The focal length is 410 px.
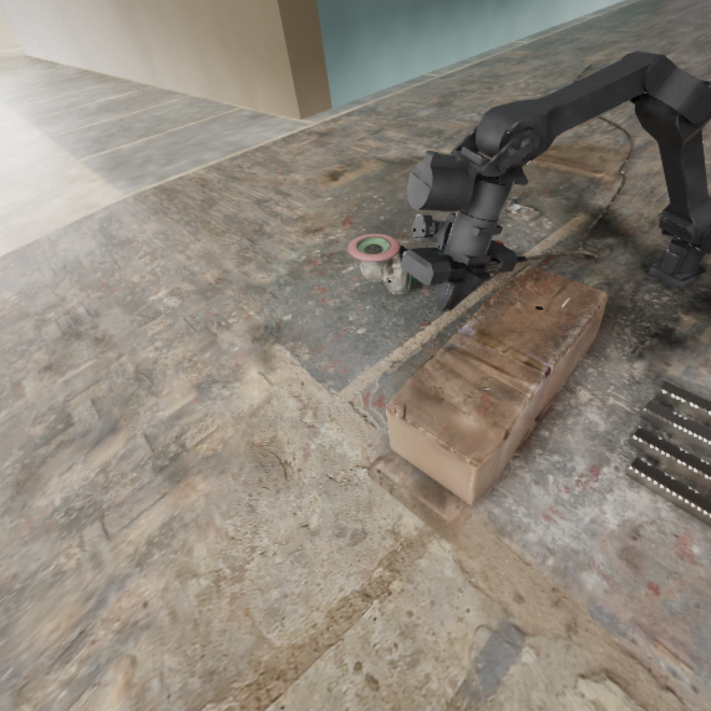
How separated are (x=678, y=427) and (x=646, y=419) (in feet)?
0.118

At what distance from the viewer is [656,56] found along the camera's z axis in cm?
44.1

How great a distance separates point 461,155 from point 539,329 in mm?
275

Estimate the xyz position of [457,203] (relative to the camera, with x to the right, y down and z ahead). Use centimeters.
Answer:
(13.3, -18.6, 48.4)

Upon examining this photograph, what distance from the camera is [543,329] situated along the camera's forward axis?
592mm

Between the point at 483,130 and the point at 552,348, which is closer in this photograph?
the point at 483,130

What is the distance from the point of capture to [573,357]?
0.605m

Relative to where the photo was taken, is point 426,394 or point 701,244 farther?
point 701,244

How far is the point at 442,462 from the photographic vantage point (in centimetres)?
52.0

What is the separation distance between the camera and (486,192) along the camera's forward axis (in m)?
0.491

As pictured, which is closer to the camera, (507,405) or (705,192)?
(507,405)

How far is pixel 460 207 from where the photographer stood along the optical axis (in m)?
0.492

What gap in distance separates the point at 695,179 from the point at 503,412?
483mm

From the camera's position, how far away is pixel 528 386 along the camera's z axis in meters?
0.527

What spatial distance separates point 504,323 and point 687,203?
361mm

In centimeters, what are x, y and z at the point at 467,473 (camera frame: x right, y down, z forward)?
(14.0, 14.0, 49.3)

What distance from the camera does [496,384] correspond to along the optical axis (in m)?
0.537
